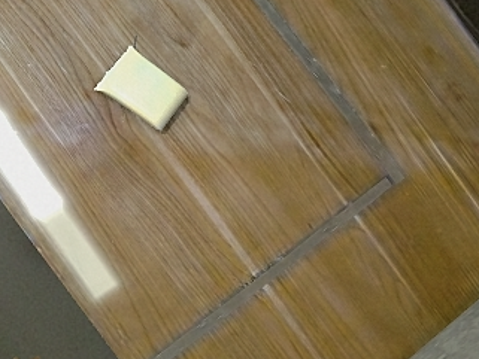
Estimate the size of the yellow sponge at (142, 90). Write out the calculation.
True size ≈ 10.7 cm
Edge pixels: (112, 67), (174, 114)
Size in pixels = √((174 − 112)² + (114 − 67)²) = 78 px
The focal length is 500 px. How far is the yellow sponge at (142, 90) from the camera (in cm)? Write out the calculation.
Depth = focal length × true size ÷ size in pixels = 500 × 10.7 ÷ 78 = 68.6 cm
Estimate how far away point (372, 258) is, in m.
0.739
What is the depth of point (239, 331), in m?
0.697
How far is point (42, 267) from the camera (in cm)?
149.8
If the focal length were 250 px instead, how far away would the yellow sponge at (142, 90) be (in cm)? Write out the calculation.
Depth = focal length × true size ÷ size in pixels = 250 × 10.7 ÷ 78 = 34.3 cm
